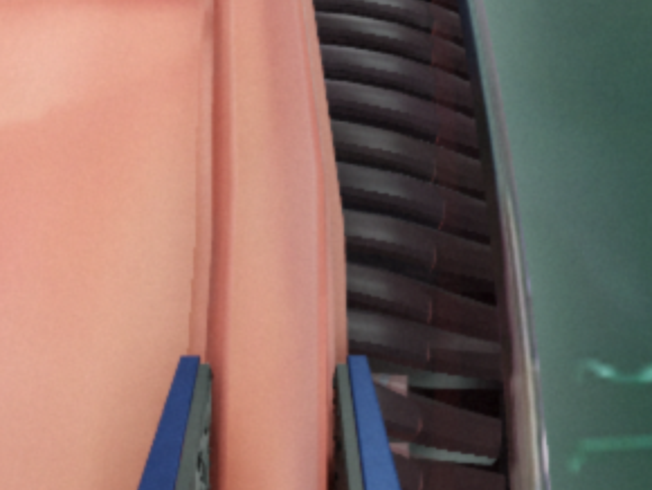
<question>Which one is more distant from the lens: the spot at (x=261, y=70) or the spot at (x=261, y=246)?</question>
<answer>The spot at (x=261, y=70)</answer>
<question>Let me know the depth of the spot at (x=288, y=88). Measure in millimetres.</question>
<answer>153 millimeters</answer>
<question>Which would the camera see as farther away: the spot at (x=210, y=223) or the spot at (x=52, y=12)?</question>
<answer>The spot at (x=52, y=12)</answer>
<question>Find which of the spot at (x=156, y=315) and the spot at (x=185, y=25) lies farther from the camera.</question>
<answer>The spot at (x=185, y=25)</answer>
